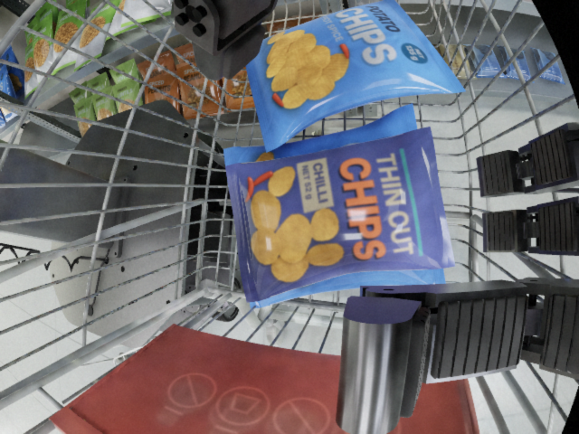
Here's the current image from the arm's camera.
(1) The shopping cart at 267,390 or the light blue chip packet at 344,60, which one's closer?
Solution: the shopping cart
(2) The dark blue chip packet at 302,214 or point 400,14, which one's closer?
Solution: the dark blue chip packet at 302,214
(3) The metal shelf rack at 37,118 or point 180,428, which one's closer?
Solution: point 180,428
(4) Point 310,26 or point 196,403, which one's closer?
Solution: point 196,403
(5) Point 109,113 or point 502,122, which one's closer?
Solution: point 502,122
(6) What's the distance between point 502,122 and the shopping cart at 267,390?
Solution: about 0.982 metres
